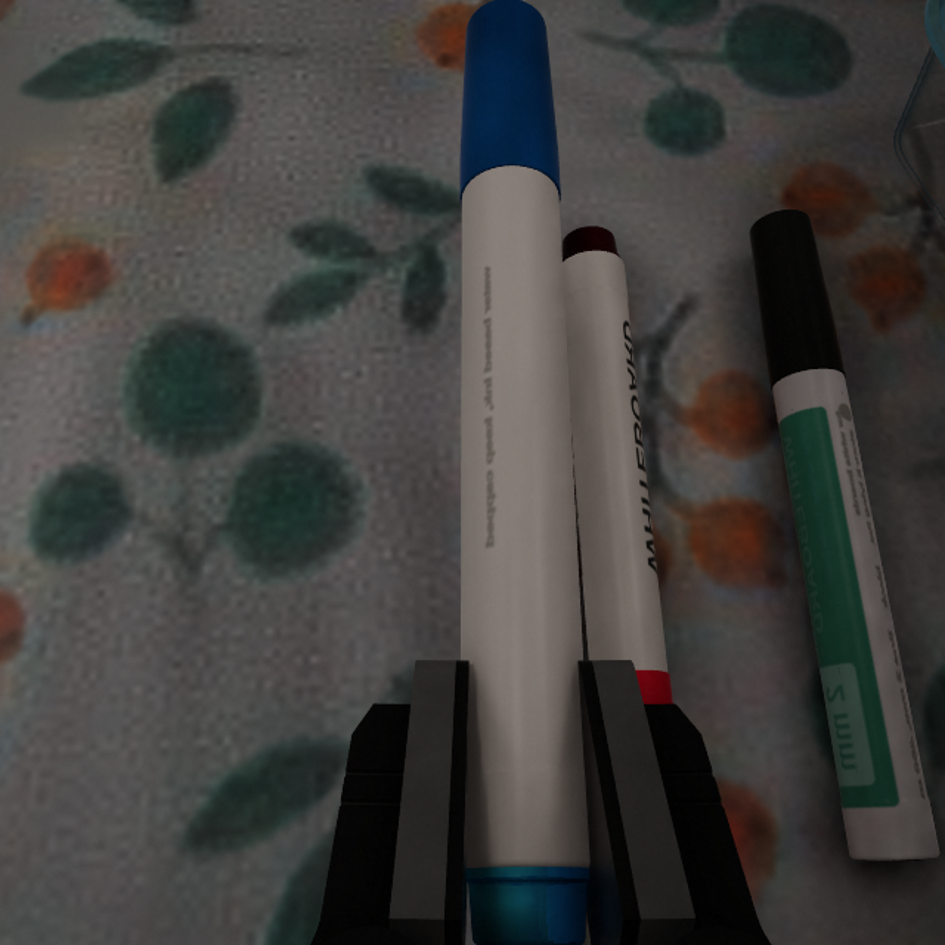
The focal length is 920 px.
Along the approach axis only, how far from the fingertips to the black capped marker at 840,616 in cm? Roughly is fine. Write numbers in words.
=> seven centimetres
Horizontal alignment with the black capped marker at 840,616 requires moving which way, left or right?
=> right
